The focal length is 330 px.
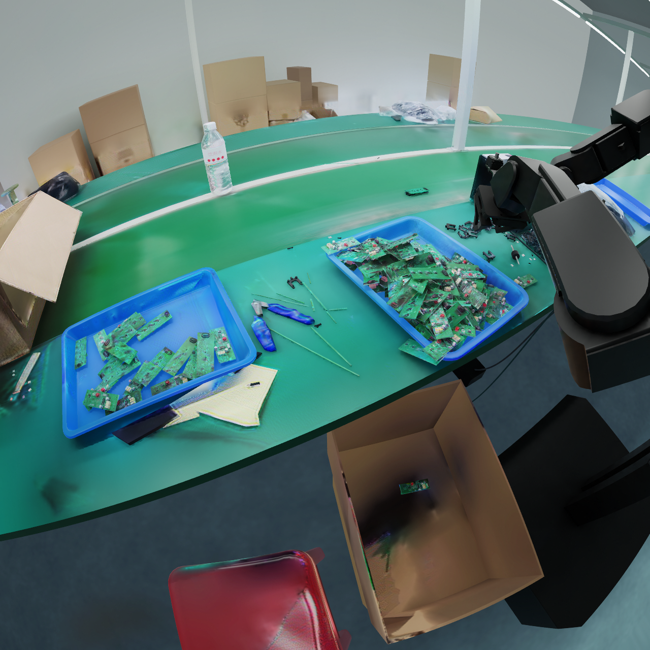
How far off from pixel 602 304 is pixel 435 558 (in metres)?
0.689

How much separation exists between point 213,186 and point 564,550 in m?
1.464

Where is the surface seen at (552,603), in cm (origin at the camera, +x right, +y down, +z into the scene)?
(59.2, 72.5, 50.6)

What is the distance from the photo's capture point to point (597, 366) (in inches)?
7.81

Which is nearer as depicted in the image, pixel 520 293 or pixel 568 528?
pixel 520 293

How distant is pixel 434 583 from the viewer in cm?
56.1

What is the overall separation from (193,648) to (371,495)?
0.528 metres

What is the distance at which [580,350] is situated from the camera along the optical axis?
207mm

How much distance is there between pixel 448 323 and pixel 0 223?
48.91 inches

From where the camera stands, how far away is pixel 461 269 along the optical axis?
1.945ft

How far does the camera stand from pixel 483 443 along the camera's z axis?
0.581 meters

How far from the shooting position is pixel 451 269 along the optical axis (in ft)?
1.939

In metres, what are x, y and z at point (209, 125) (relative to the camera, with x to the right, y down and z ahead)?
(-0.317, -0.550, 0.768)

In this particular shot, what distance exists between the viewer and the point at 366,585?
472mm

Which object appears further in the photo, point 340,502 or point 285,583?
point 340,502

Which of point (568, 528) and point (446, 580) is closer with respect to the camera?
point (446, 580)

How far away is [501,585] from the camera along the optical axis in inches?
17.11
